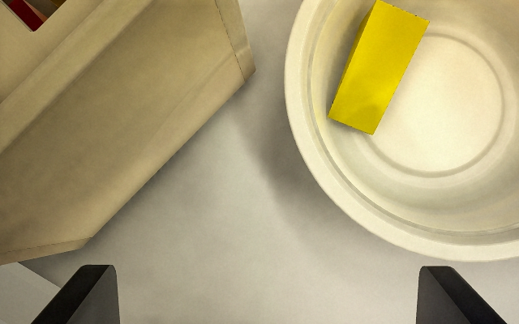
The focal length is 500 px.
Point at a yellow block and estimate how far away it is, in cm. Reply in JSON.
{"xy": [379, 65], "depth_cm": 24.9}
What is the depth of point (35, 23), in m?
0.241
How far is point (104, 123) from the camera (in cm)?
17.1
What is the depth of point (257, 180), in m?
0.271
